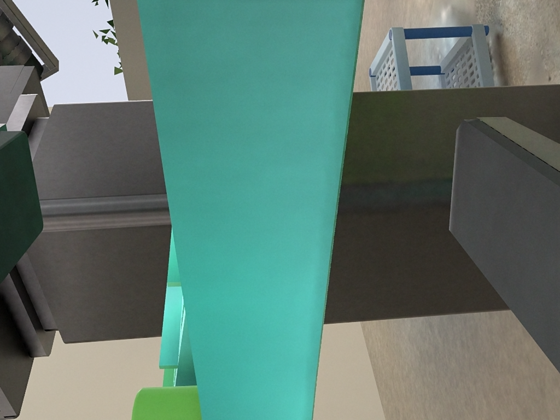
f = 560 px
Relative to the camera, the grey blue shelf rack at column 468, row 39 sits at a depth of 1.201 meters.
The camera's distance to the spot at pixel column 346, row 148 comes out to 0.447 meters.
The image puts the spot at pixel column 477, row 162 at a depth of 0.069 meters.
